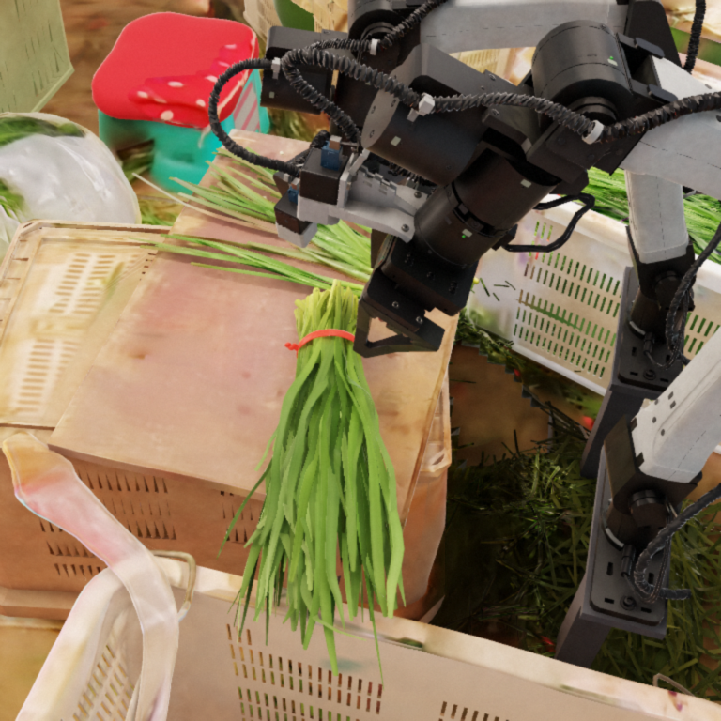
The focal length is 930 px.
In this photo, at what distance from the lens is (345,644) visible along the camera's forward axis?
0.935 metres

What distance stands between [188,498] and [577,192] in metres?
0.654

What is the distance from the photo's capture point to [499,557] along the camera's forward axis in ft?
4.171

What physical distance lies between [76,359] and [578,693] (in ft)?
2.238

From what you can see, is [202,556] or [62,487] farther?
[202,556]

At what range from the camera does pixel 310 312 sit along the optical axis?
43.22 inches

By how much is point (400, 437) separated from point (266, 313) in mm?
248

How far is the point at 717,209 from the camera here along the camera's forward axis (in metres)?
1.414

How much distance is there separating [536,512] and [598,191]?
0.537 meters

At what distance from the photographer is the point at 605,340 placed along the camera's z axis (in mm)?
1485

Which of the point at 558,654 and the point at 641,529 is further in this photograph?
the point at 558,654

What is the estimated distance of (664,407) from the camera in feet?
2.655

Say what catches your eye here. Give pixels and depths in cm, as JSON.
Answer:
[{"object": "green onion", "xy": [214, 199], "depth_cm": 127.9}, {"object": "white plastic basket", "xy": [608, 255], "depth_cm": 136.3}, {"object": "plastic strip", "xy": [48, 481], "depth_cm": 98.0}]

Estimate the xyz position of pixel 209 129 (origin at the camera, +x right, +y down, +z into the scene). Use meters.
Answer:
(-0.280, -0.430, 1.737)

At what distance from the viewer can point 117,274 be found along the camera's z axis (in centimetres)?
122.8

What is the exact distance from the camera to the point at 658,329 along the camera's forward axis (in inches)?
43.86

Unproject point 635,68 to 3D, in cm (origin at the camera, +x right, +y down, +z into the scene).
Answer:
(17.2, -18.4, 58.6)

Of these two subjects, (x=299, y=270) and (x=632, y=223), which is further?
(x=299, y=270)
